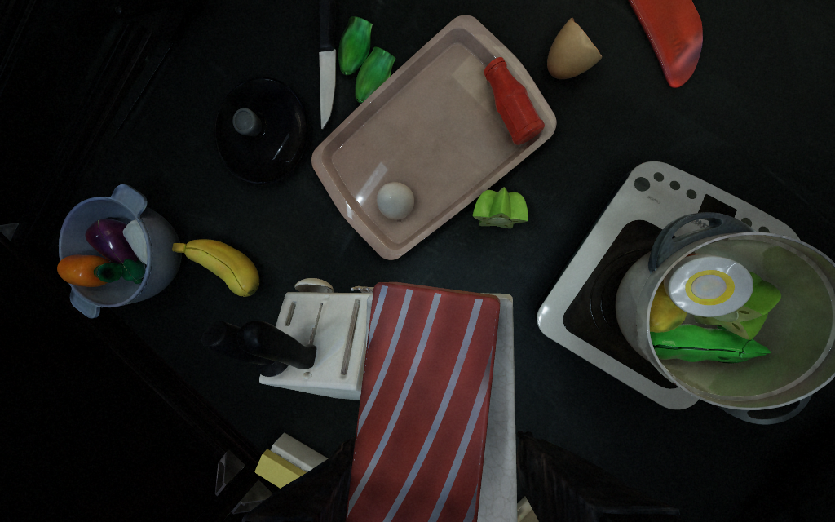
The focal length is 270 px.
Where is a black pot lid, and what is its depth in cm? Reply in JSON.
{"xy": [276, 123], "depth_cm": 29.7}
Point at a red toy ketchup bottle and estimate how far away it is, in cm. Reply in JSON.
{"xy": [516, 103], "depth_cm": 24.5}
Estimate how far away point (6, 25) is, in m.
0.344
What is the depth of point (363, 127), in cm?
29.6
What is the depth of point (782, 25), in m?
0.237
